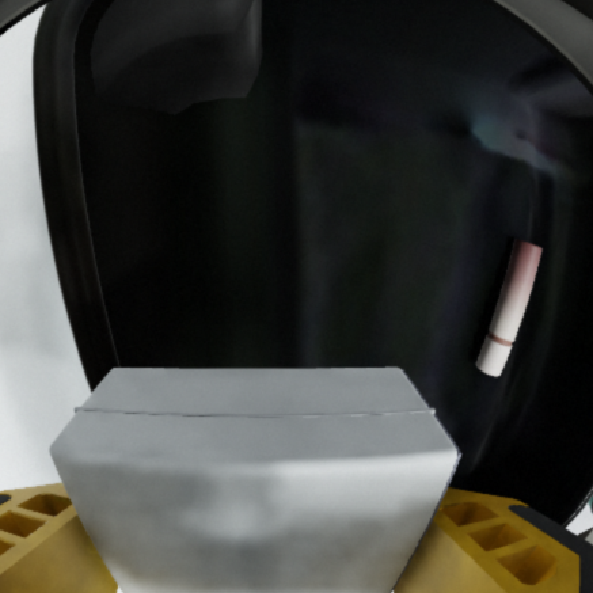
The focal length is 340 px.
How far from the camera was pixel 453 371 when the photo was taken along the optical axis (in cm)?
22.1

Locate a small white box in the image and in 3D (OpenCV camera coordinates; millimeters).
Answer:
(326, 490), at (6, 31, 49)

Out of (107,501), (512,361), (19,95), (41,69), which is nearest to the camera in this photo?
(107,501)

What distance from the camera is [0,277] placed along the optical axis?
0.179m

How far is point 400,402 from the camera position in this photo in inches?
2.59

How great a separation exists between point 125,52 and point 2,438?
1.086 feet

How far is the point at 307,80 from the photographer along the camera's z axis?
0.161 metres

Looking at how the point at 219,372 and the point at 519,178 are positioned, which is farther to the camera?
the point at 519,178

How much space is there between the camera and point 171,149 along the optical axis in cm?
16.6

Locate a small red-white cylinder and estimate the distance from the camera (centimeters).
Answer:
(528, 265), 18.0 centimeters

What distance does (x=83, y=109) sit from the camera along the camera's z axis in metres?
0.097

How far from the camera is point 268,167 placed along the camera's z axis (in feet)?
0.576

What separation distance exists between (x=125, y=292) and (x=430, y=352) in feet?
0.609

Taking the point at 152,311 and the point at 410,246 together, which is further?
the point at 410,246

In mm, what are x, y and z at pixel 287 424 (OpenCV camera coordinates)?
(-1, 22, 58)

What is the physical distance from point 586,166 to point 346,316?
0.214 m

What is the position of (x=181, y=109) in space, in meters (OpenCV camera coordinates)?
(-0.058, -0.104, 0.161)

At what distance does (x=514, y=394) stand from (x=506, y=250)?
120 millimetres

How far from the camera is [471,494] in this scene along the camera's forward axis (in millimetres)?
68
